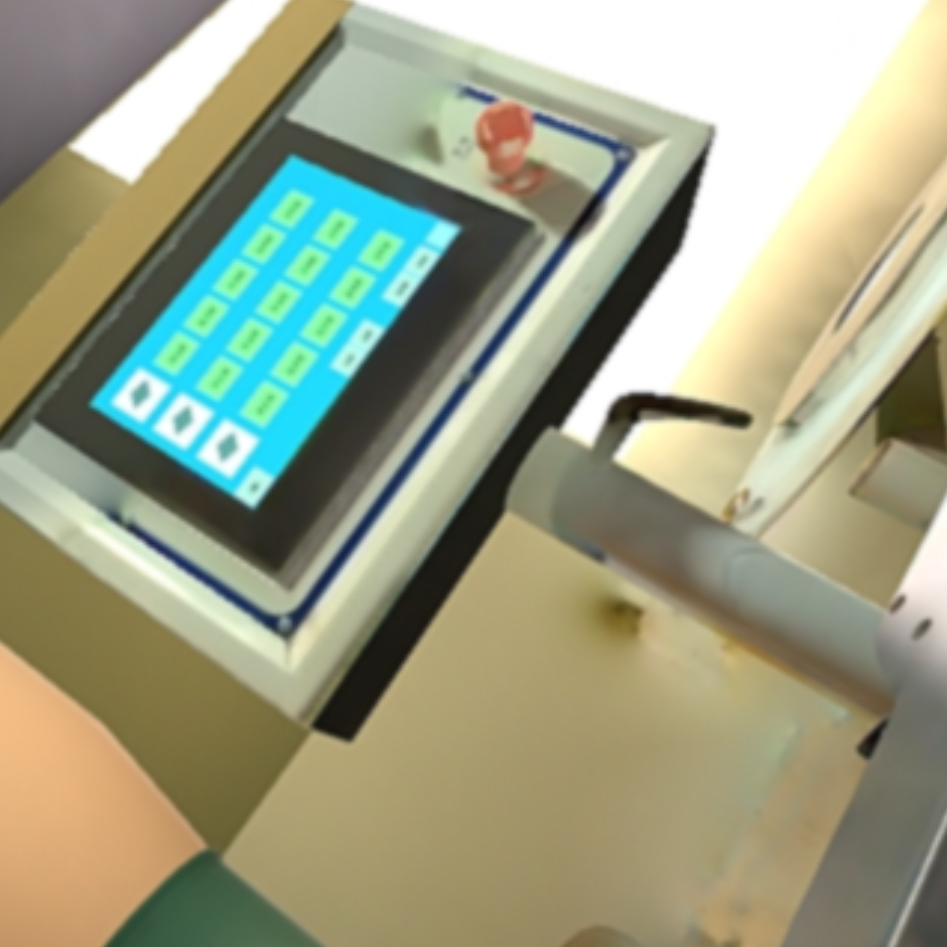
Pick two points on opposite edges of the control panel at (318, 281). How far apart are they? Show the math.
Actual span ≈ 43.6 cm
Endpoints: (115, 589), (476, 44)
Span in pixels = sqrt((476 - 115)^2 + (589 - 44)^2) = 654 px
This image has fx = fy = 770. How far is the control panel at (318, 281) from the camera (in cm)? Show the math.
Distance from the camera = focal length * actual span / span in pixels = 770 * 43.6 / 654 = 51.3 cm
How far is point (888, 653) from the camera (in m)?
0.319
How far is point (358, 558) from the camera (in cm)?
43.2
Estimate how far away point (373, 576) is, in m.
0.420
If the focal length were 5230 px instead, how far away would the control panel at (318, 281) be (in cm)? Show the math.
Distance from the camera = focal length * actual span / span in pixels = 5230 * 43.6 / 654 = 348.7 cm
